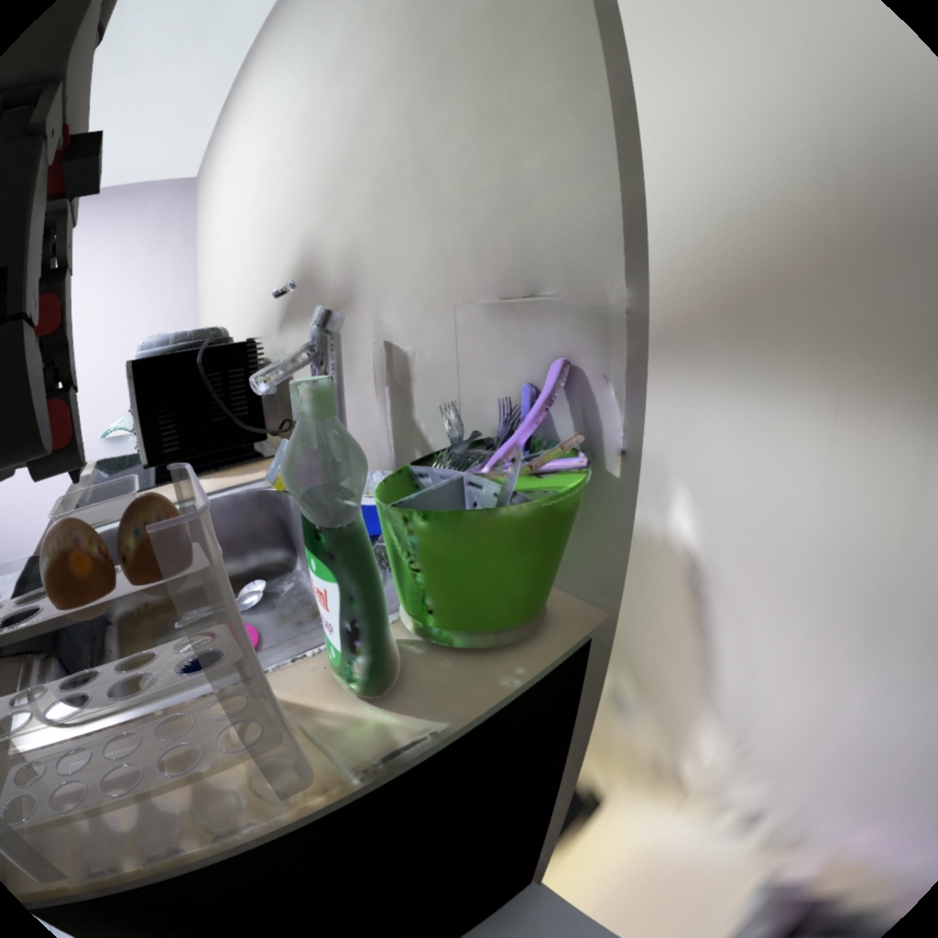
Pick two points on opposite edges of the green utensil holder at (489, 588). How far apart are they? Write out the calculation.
Physical size ≈ 14.8 cm
Edges: (385, 546), (565, 548)
Apparent size = sqrt((565 - 385)^2 + (548 - 546)^2) = 180 px
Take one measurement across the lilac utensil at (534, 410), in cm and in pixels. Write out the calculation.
Physical size ≈ 11.5 cm
Edges: (495, 470), (568, 360)
Apparent size = sqrt((568 - 495)^2 + (470 - 360)^2) = 132 px
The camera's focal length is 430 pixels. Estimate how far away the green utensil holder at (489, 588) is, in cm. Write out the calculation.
Distance = focal length * physical size / apparent size = 430 * 14.8 / 180 = 35.4 cm
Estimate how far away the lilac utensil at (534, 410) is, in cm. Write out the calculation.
Distance = focal length * physical size / apparent size = 430 * 11.5 / 132 = 37.5 cm
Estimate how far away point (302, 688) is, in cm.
31.1
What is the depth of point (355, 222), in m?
0.589
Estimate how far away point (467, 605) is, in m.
0.338
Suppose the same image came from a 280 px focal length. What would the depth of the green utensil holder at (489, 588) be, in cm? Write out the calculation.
Distance = focal length * physical size / apparent size = 280 * 14.8 / 180 = 23.0 cm
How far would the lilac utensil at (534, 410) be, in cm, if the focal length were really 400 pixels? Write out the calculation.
Distance = focal length * physical size / apparent size = 400 * 11.5 / 132 = 34.8 cm
